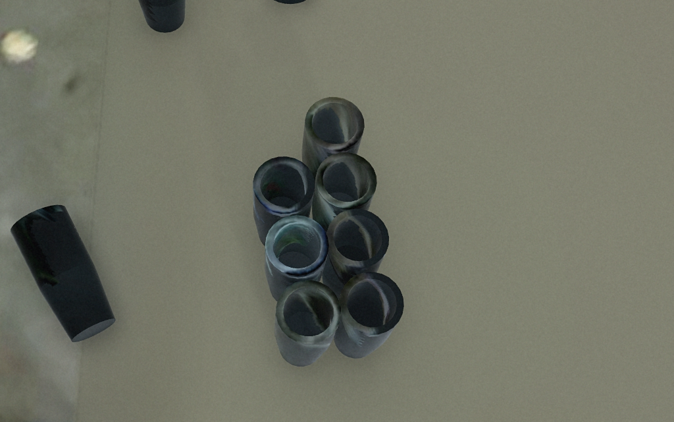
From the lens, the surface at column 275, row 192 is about 353 mm away.
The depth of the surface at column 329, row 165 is 331 mm.
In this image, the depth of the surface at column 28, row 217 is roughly 340 mm.
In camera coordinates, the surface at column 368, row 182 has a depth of 332 mm.
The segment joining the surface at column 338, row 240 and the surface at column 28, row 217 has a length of 124 mm.
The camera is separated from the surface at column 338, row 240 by 343 mm.
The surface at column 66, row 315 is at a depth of 334 mm.
